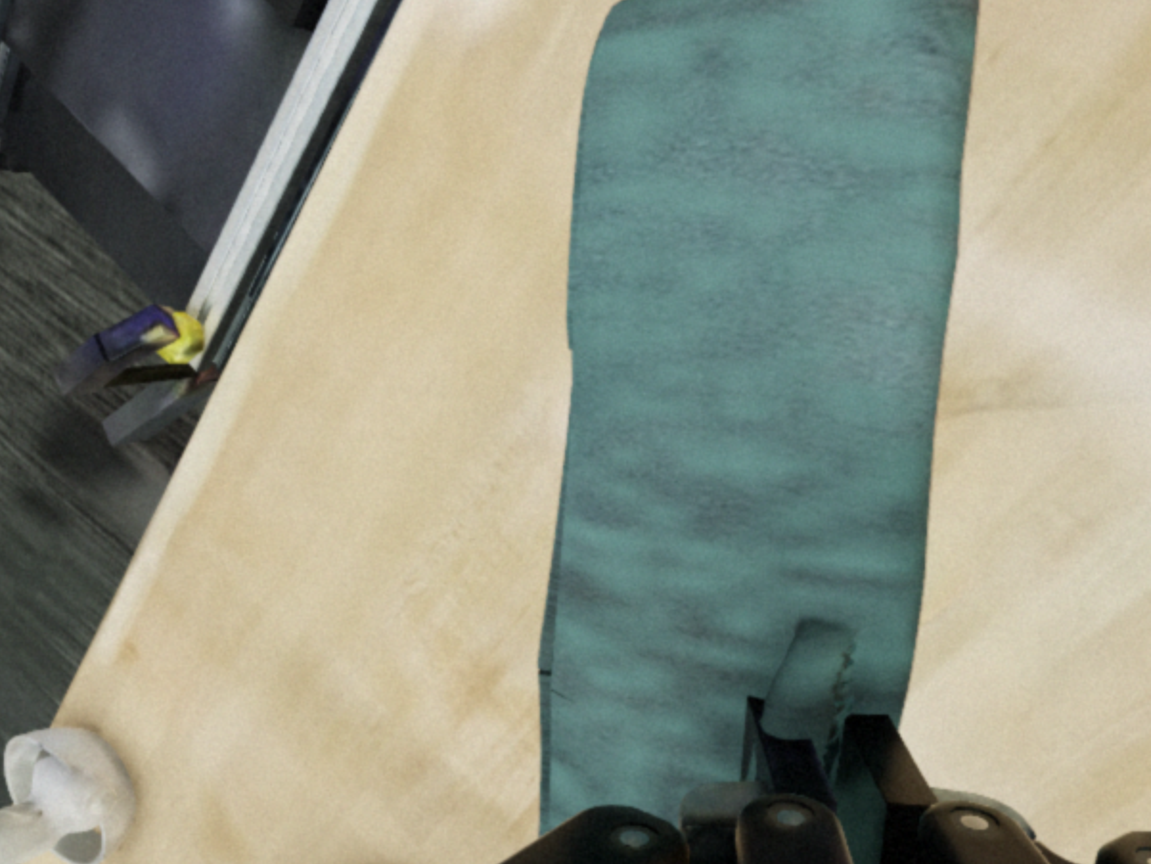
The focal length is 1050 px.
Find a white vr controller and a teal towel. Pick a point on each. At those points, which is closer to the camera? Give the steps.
White vr controller: pixel (45, 790), depth ≈ 66.1 cm
Teal towel: pixel (789, 443), depth ≈ 15.0 cm
Compare the depths: 15.0 < 66.1
Closer to the camera: teal towel
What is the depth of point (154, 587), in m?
0.64
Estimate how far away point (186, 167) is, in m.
0.59
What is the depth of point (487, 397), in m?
0.48
